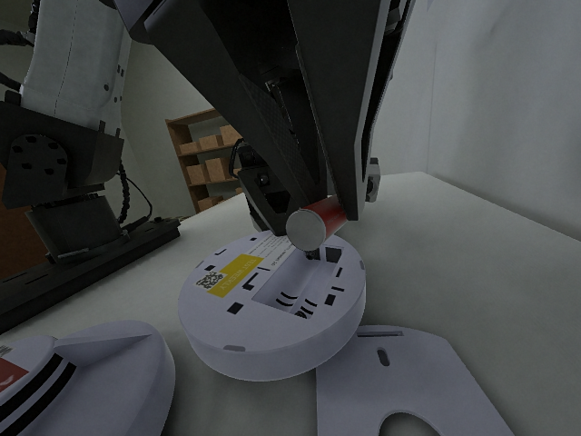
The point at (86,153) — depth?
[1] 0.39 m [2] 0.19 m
2
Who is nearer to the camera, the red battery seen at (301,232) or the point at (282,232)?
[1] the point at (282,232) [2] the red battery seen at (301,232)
2
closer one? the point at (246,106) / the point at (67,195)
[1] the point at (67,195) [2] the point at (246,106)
2
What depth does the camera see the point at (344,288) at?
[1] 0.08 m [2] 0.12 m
1
